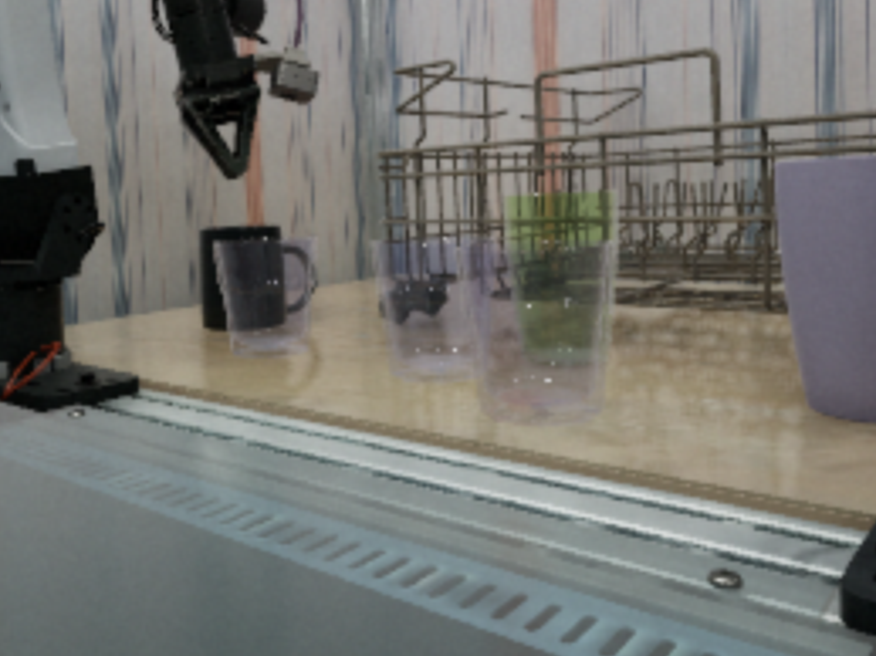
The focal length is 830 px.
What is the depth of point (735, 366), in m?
0.533
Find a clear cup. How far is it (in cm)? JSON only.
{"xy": [522, 363], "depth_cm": 41.3}
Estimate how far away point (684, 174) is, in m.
1.051
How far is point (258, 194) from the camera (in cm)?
118.7
